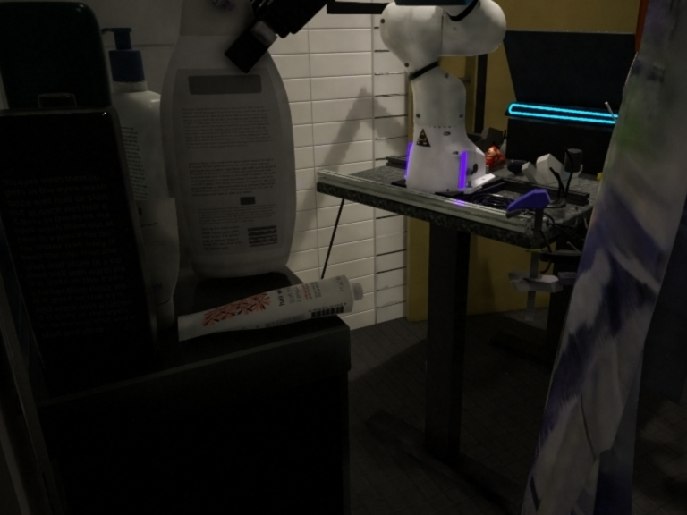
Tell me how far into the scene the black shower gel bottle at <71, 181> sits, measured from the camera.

0.36 m

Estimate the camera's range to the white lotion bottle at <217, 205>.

0.50 m

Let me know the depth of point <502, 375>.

2.04 m

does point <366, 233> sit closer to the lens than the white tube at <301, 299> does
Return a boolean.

false

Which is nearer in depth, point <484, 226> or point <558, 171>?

point <484, 226>

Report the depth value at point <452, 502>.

1.52 m

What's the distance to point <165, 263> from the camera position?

0.45 m

